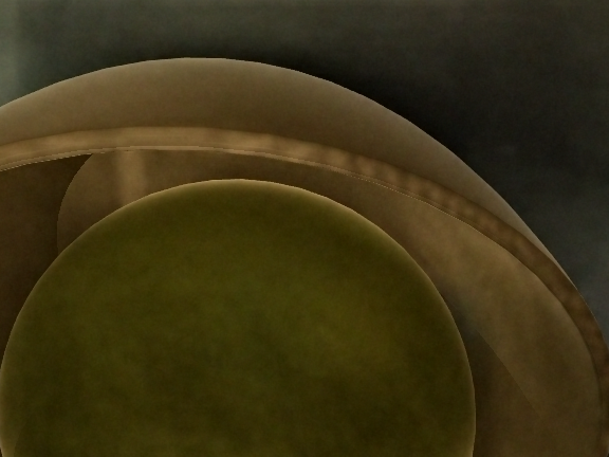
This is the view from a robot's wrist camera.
The range from the camera to the surface at (428, 310) is 7.6 centimetres.
The z-distance from the camera to the surface at (264, 231) is 7.1 centimetres.
Along the camera's viewing axis, the surface at (219, 343) is 6.3 centimetres out.
